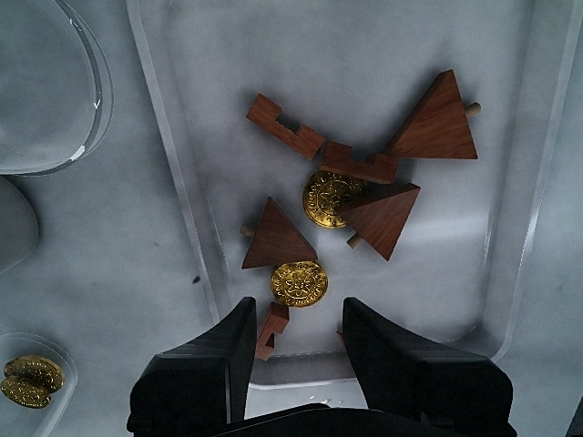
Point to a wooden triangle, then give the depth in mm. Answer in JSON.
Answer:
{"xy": [383, 231], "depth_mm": 143}

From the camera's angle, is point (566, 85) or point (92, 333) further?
point (92, 333)

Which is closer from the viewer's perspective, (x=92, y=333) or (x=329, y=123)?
(x=329, y=123)

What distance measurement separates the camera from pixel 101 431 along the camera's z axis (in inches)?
8.30

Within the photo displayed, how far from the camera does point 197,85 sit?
0.404 feet

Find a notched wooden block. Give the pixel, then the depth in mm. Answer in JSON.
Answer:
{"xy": [382, 172], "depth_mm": 128}

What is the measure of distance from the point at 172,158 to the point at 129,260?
3.13 inches

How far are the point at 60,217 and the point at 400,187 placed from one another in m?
0.192

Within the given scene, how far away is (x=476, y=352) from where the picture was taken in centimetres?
17.6

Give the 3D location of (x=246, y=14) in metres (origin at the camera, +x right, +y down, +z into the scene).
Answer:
(-0.020, -0.089, 0.115)

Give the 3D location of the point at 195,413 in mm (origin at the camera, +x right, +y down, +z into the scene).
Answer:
(-24, 48, 64)

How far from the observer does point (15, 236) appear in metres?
0.130

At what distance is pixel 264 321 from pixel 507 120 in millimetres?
168

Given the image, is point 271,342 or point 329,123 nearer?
point 329,123

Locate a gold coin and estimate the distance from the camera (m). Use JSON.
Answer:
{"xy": [294, 277], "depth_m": 0.159}

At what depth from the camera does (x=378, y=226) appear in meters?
0.141

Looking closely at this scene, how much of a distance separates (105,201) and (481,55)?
0.203 meters

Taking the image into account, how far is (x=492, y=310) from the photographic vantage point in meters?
0.168

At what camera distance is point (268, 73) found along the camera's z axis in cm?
12.3

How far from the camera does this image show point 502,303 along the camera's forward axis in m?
0.161
